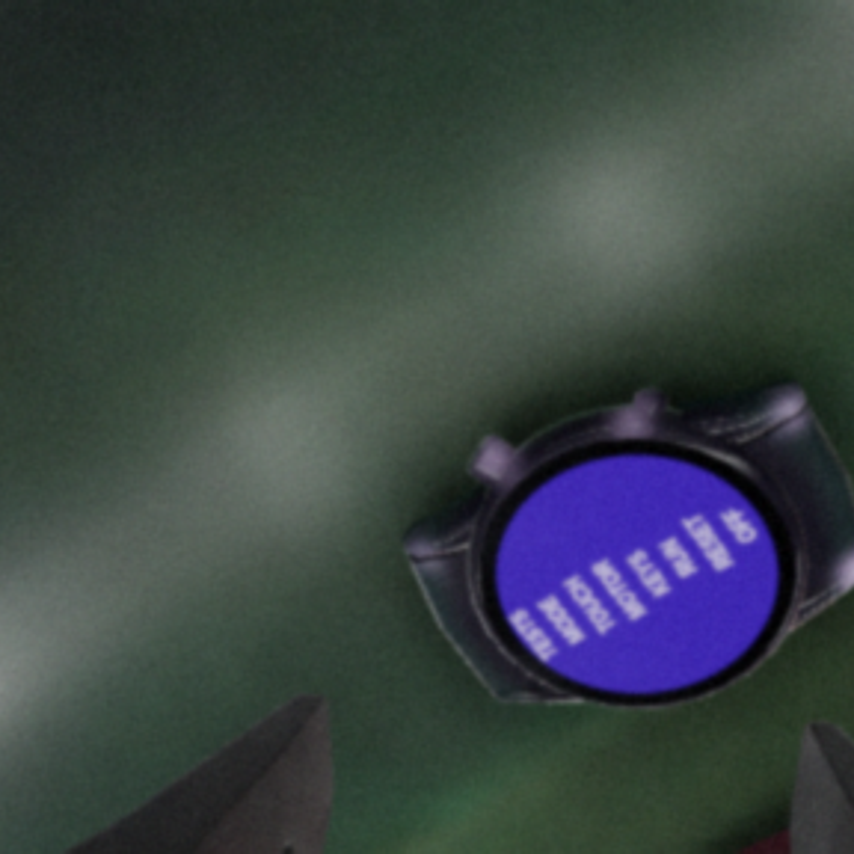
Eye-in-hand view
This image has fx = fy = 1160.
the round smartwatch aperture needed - 5.5 cm
